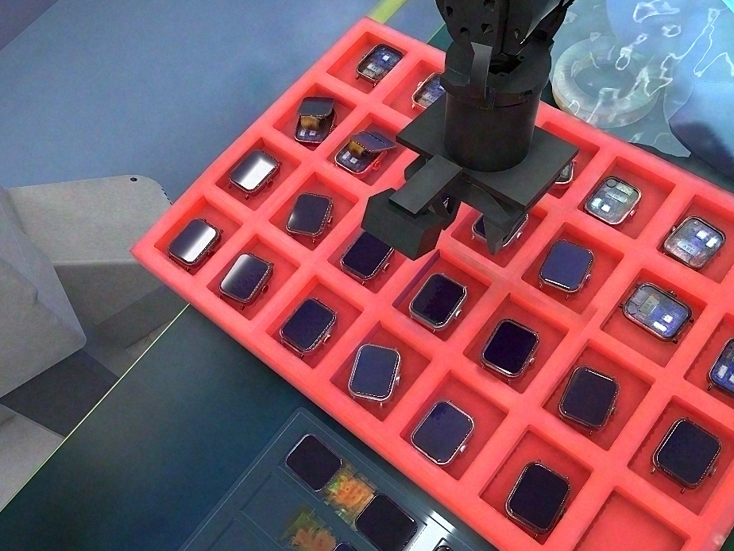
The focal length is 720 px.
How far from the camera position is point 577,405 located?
53.1cm

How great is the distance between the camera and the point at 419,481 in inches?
20.70

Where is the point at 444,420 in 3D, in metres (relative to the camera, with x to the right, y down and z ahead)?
(0.058, 0.108, 0.539)

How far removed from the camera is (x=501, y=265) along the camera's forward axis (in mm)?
605

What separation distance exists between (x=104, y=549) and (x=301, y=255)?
0.279m

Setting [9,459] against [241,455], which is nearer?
[241,455]

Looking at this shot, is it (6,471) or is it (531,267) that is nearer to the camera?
(531,267)

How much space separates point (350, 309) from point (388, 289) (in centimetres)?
3.8

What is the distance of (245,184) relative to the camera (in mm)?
665

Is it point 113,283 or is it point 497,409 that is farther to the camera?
point 113,283

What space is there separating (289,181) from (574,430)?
325 millimetres

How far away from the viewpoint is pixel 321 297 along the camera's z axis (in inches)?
24.18

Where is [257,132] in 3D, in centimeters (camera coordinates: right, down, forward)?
(-10.5, -13.7, 68.9)

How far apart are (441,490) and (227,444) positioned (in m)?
0.179

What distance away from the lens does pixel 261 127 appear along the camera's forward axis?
0.692 meters

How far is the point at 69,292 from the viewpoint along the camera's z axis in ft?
3.475

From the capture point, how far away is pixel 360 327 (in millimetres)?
581
